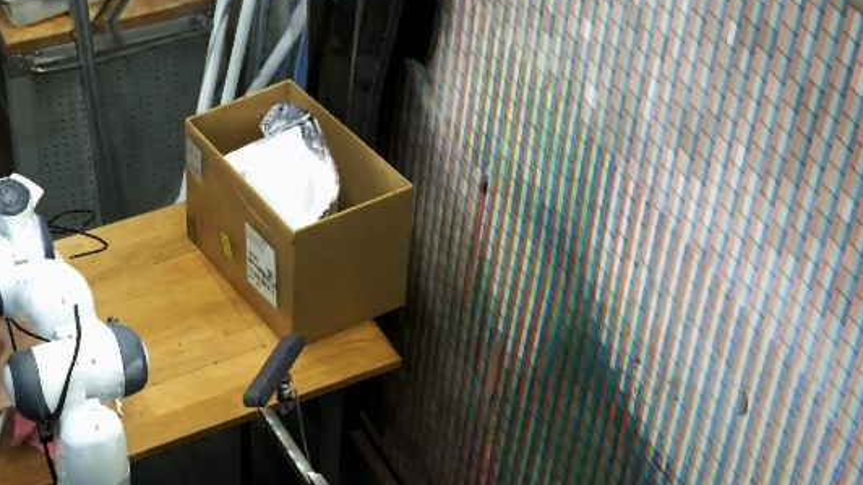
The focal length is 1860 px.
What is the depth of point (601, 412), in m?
3.455
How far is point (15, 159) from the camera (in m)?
4.434
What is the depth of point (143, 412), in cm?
347.6
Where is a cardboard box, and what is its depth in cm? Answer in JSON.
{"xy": [339, 286], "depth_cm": 357.7}
